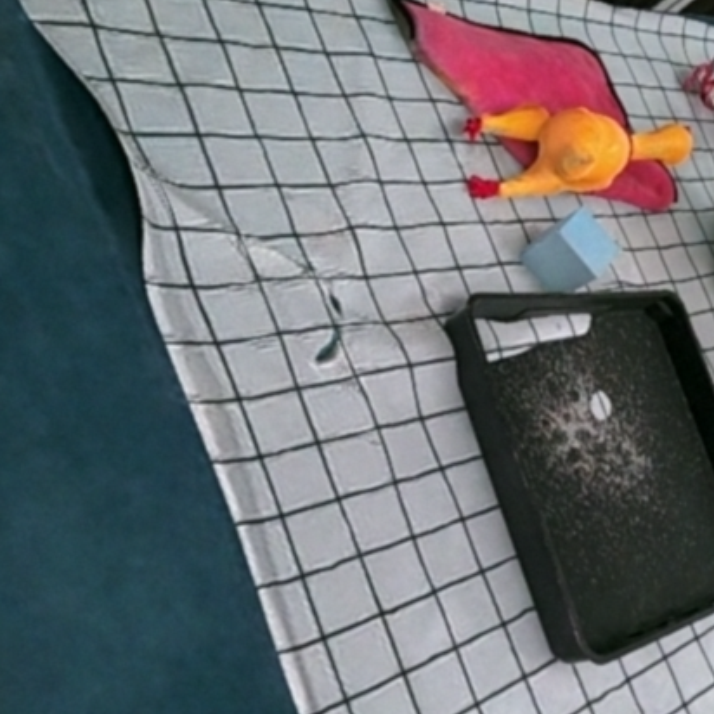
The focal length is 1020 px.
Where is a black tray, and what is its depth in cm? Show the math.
Position in the image: (609, 576)
Edges: (545, 293), (676, 630)
Apparent span = √((676 − 545)² + (630 − 293)²) = 362 px
Physical span ≈ 28.3 cm
Distance = focal length × physical span ÷ apparent span = 1020 × 28.3 ÷ 362 = 79.7 cm
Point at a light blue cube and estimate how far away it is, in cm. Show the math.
Position in the image: (558, 260)
Edges: (539, 280), (602, 227)
Apparent span = √((602 − 539)² + (280 − 227)²) = 82 px
Physical span ≈ 7.1 cm
Distance = focal length × physical span ÷ apparent span = 1020 × 7.1 ÷ 82 = 88.3 cm
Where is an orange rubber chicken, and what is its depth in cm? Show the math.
Position in the image: (595, 146)
Edges: (575, 109), (580, 192)
Apparent span = √((580 − 575)² + (192 − 109)²) = 83 px
Physical span ≈ 7.4 cm
Distance = focal length × physical span ÷ apparent span = 1020 × 7.4 ÷ 83 = 90.9 cm
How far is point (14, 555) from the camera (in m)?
0.508
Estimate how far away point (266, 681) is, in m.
0.570
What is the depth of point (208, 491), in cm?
59.1
